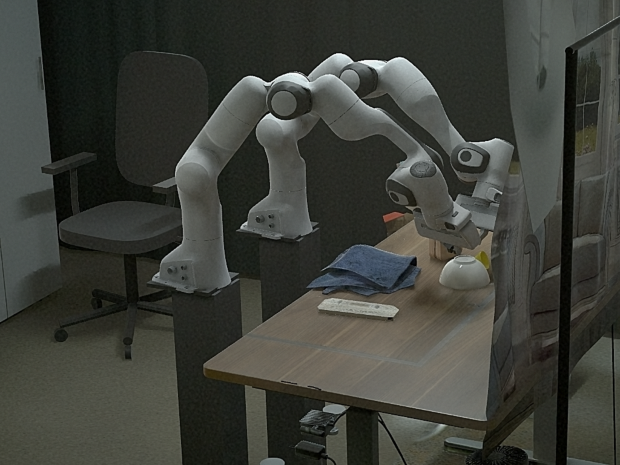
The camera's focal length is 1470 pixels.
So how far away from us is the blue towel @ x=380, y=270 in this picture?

4.07 meters

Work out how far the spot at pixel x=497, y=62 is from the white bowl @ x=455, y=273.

1.94 meters

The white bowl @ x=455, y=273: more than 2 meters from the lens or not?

yes

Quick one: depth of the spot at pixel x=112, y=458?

5.03 meters

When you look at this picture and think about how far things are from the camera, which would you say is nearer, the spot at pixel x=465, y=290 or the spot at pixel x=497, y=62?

the spot at pixel x=465, y=290

